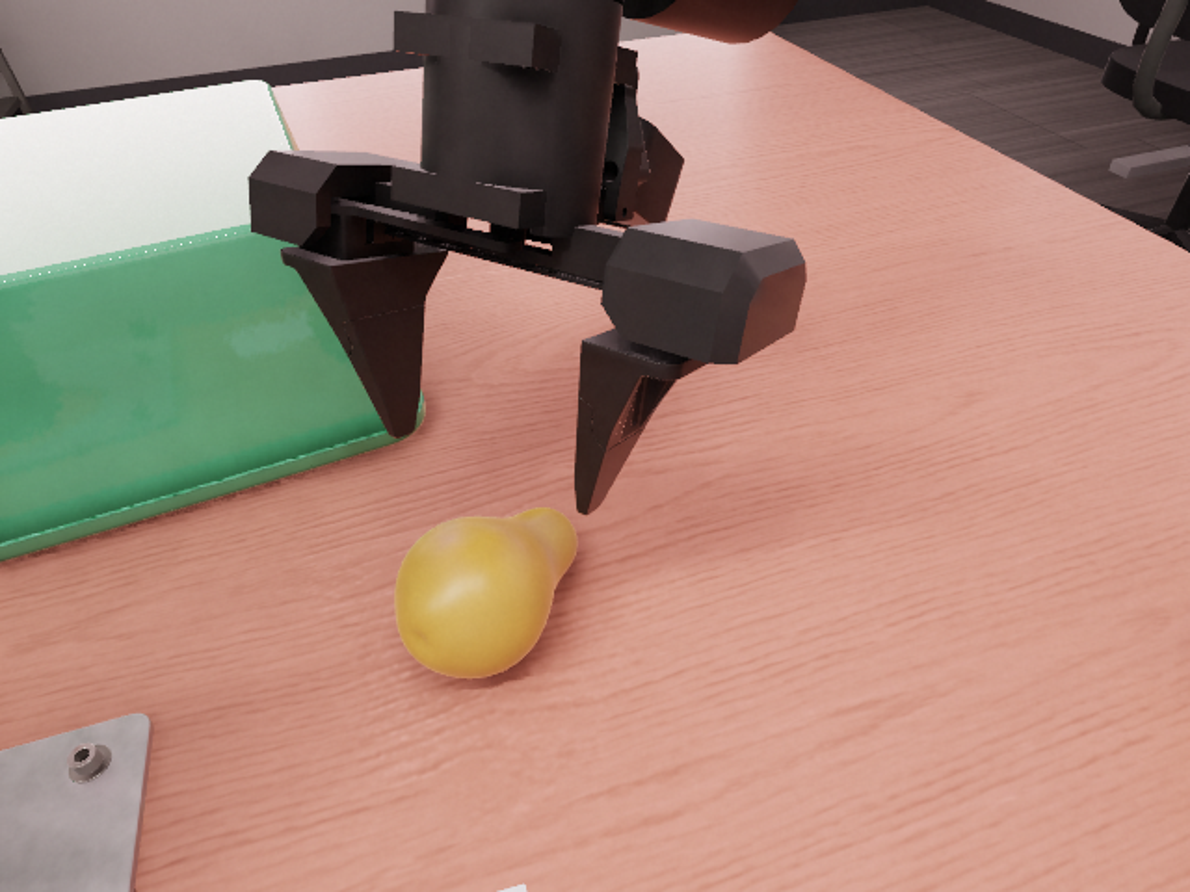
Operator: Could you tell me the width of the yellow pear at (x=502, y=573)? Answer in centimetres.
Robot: 6.0 cm
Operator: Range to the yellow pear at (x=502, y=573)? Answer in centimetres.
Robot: The camera is 28.3 cm from the yellow pear at (x=502, y=573).
